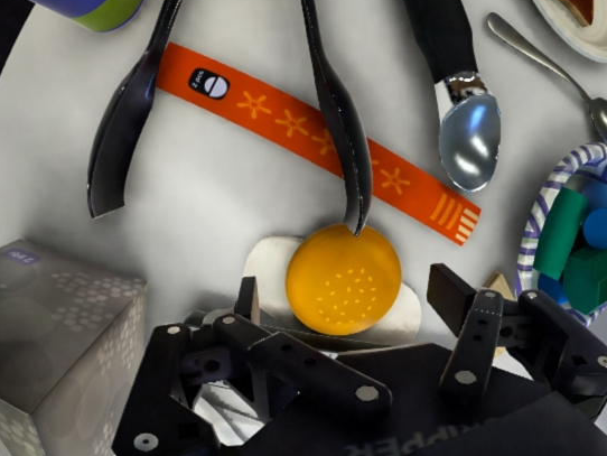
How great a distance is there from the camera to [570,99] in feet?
0.610

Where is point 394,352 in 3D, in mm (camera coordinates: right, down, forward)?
(28, 37, 93)

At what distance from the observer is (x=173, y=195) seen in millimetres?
187

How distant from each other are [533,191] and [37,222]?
1.176ft

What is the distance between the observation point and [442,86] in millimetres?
161

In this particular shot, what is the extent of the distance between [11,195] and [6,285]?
87mm

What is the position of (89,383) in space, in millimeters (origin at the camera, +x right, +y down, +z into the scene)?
(-99, 75, 121)

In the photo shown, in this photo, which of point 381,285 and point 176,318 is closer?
point 381,285

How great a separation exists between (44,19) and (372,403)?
278 millimetres

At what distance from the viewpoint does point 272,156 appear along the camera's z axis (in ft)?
0.608

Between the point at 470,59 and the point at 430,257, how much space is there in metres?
0.125

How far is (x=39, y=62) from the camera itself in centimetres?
15.5

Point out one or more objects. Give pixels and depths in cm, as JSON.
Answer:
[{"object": "orange strip", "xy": [229, 89], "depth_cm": 16.9}, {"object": "black handled ice cream scoop", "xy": [463, 108], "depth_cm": 16.6}, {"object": "grey tissue box", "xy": [25, 369], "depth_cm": 8.9}]

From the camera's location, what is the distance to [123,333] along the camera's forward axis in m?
0.165

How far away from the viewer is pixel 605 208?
151 mm

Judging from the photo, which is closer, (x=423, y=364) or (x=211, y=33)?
(x=423, y=364)

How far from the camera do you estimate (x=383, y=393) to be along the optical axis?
0.067 metres
